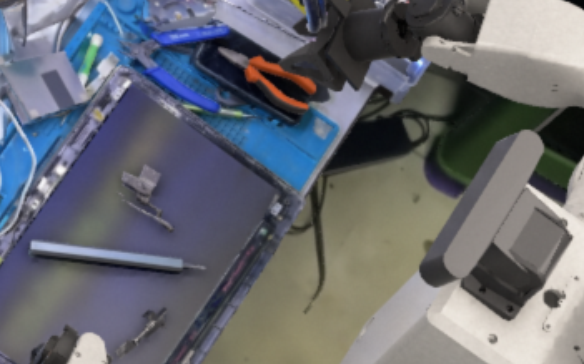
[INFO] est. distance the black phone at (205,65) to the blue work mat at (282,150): 13 centimeters.
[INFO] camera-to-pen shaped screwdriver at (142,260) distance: 437 centimeters.
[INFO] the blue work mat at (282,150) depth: 451 centimeters.
